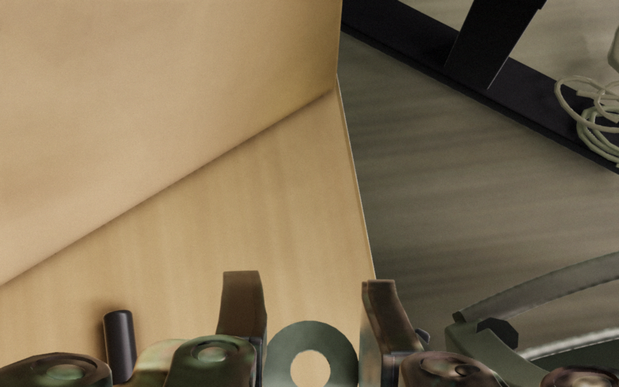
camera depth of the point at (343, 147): 29.8 centimetres.
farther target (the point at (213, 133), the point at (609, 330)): The point at (609, 330).
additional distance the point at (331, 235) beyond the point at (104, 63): 10.1 centimetres.
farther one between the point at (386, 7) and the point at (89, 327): The point at (386, 7).
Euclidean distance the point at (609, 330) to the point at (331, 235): 26.1 centimetres.
